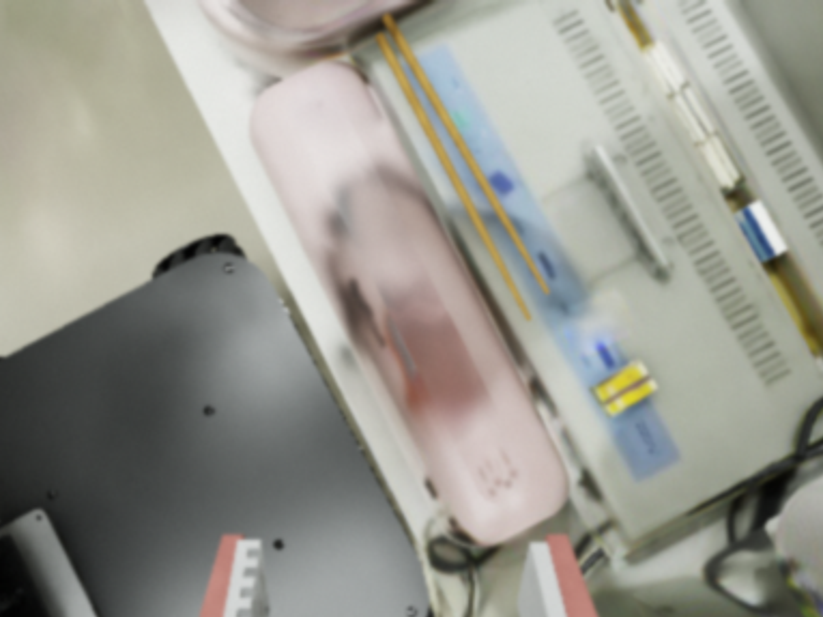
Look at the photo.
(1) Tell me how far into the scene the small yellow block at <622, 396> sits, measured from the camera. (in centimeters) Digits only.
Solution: 44.7
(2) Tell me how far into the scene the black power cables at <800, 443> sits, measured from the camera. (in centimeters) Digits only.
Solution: 44.2
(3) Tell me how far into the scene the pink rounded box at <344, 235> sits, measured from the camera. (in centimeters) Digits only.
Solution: 45.6
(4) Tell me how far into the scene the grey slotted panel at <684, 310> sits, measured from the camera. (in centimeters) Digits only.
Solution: 46.2
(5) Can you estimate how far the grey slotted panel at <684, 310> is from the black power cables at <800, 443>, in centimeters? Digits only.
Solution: 10.8
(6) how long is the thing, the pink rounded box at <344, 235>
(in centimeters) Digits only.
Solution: 32.7
